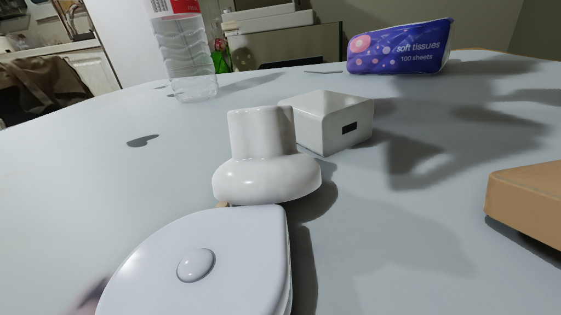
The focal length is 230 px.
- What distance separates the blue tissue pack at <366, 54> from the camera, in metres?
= 0.316
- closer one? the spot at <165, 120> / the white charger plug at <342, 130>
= white charger plug at <342, 130>
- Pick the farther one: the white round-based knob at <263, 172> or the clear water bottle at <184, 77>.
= clear water bottle
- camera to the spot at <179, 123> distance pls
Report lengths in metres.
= 0.239
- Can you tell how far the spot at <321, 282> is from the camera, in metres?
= 0.073
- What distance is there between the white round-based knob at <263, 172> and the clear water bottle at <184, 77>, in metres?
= 0.259
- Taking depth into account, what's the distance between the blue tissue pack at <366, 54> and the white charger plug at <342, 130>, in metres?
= 0.231
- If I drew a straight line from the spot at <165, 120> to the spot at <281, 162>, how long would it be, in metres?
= 0.215
